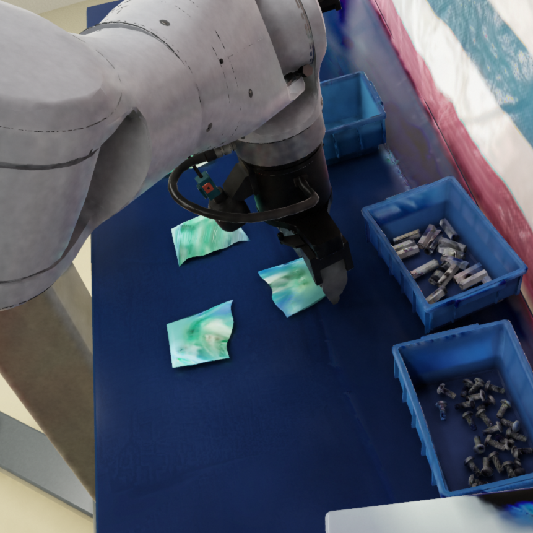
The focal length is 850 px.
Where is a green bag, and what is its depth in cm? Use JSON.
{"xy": [192, 343], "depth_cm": 77.7}
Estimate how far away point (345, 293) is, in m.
0.804
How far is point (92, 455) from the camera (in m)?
1.070
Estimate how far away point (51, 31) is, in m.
0.361
